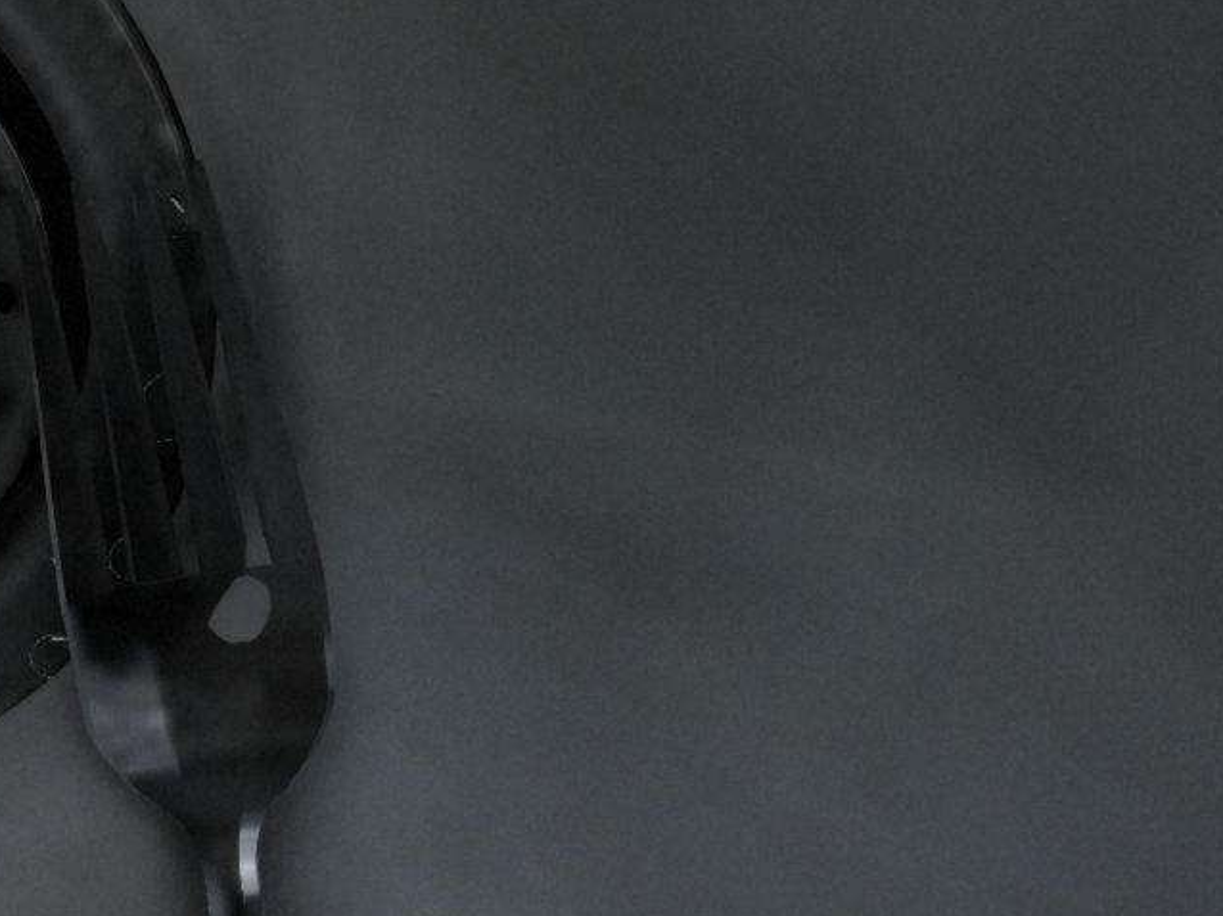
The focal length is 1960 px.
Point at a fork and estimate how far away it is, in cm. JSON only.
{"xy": [217, 694], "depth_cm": 21.7}
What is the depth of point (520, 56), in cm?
19.9
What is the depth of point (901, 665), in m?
0.22
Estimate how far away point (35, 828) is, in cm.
22.1
